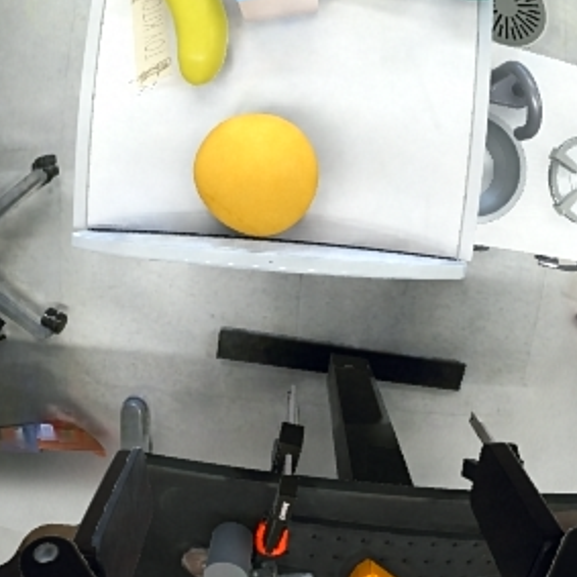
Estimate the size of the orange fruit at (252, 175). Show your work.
True span ≈ 6.3 cm
Endpoints: (194, 175), (317, 175)
Span in the image = 317 - 194 = 123 px
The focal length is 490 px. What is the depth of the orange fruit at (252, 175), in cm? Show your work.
Distance = focal length × true span / span in the image = 490 × 6.3 / 123 = 25.1 cm
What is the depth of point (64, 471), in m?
1.324
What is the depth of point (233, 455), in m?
1.274
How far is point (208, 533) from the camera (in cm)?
49.8
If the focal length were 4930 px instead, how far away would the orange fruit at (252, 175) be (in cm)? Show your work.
Distance = focal length × true span / span in the image = 4930 × 6.3 / 123 = 252.5 cm
